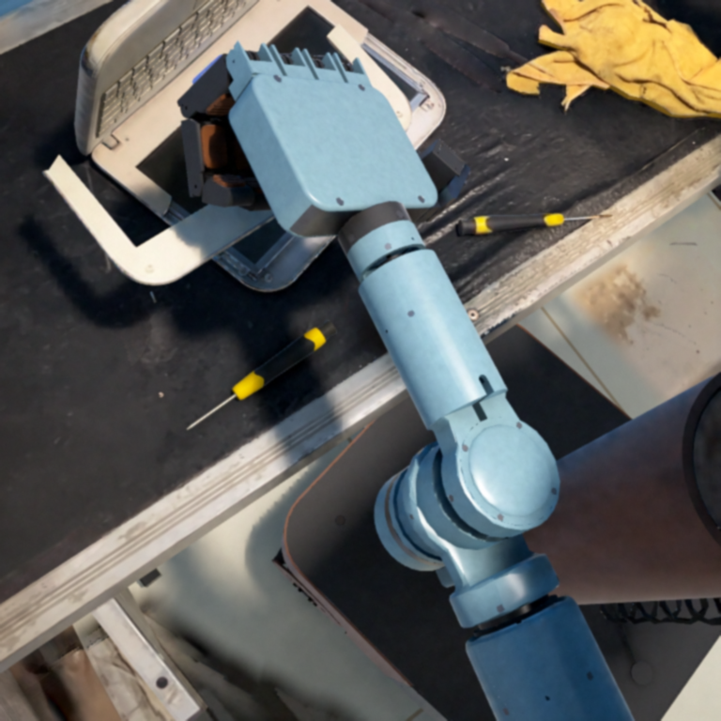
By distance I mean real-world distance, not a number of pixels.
Between point (662, 19) and point (518, 362), the distance is 50.3 centimeters.
Along the camera's viewing axis, point (662, 19) is 80.1 centimeters out.
Measured from the camera, the farther of point (371, 491) and the yellow rag at (590, 32) is point (371, 491).
From the viewpoint of this photo, point (408, 153) is 50.4 centimeters away.
Seen from the camera, point (465, 206) lies at a depth of 73.3 centimeters.
The depth of point (364, 583) is 105.9 centimeters.
Relative to the camera, point (518, 362) sits at a depth of 117.2 centimeters.
From the look of it, point (384, 419) is 112.6 centimeters from the camera.
